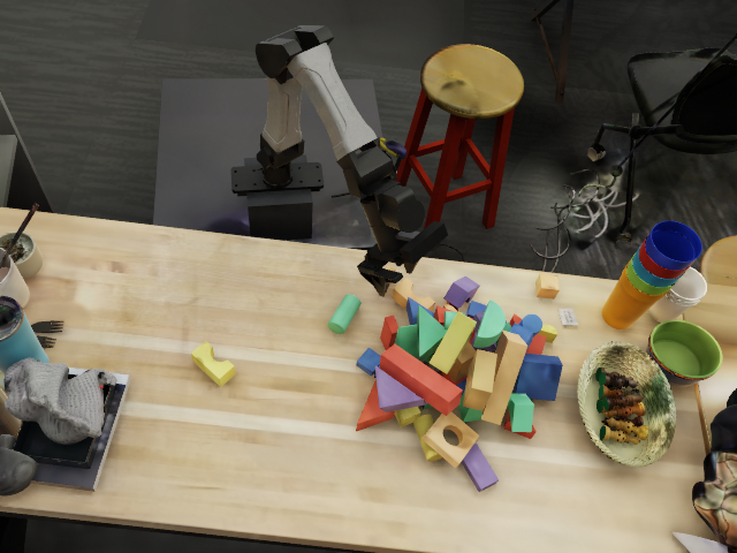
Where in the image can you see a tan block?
(481, 381)

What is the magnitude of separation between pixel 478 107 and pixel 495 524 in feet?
4.524

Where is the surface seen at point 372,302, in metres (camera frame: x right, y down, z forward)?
(0.008, 0.052, 1.434)

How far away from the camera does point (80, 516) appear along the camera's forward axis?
1177 mm

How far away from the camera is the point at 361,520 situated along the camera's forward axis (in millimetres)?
1198

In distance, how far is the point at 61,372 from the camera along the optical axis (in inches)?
45.76

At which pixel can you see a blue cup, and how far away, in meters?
(678, 245), 1.302 meters

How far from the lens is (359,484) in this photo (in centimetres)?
123.1

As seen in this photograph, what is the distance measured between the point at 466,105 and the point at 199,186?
914 millimetres

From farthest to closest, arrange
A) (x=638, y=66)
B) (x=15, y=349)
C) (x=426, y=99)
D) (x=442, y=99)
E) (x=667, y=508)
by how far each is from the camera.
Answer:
(x=638, y=66) → (x=426, y=99) → (x=442, y=99) → (x=667, y=508) → (x=15, y=349)

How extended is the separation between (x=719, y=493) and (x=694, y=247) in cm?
41.6

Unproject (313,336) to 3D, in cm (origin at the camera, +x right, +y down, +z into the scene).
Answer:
(-10.5, 11.6, 138.0)

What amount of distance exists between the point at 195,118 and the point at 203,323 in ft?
2.307

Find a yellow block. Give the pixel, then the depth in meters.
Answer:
[420,422], 1.267 meters

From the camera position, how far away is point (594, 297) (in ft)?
4.868

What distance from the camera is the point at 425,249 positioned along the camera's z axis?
1.218 m

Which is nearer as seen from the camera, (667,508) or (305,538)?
(305,538)

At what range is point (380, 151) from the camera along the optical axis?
121.4 cm

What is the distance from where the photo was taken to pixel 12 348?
3.817ft

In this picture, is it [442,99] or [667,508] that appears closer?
[667,508]
